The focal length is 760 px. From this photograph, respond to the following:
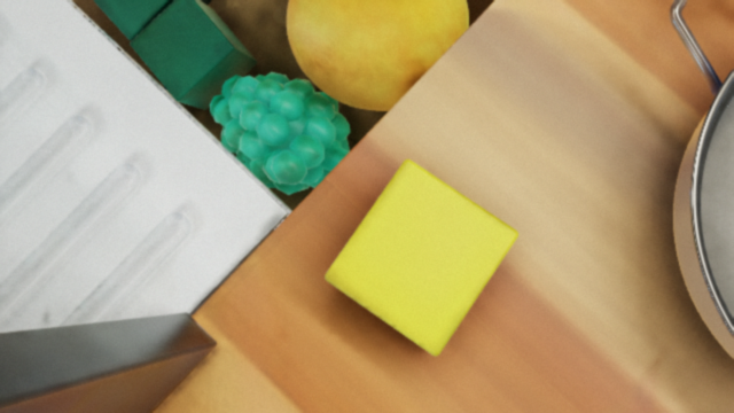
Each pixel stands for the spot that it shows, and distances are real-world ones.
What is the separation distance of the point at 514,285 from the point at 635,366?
0.034m

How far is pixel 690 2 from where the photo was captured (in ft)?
0.637

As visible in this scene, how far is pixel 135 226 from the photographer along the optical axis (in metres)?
0.192

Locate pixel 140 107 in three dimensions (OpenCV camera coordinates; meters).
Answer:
(-0.058, -0.025, 0.196)

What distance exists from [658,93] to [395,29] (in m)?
0.081

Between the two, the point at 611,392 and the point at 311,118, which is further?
the point at 311,118

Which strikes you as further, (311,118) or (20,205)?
(311,118)

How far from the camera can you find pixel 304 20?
243mm

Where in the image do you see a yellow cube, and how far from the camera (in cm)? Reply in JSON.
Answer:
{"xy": [405, 241], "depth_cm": 15.9}

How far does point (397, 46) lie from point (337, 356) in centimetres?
10.0

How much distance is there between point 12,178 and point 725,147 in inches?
7.04

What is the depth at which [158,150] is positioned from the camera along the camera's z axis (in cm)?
19.4

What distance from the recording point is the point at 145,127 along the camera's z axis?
0.195m

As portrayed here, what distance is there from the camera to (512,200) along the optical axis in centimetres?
18.9

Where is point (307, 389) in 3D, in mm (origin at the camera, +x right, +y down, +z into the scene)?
(-14, 44, 184)

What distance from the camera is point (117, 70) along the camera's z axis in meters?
0.198

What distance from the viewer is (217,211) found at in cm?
19.1
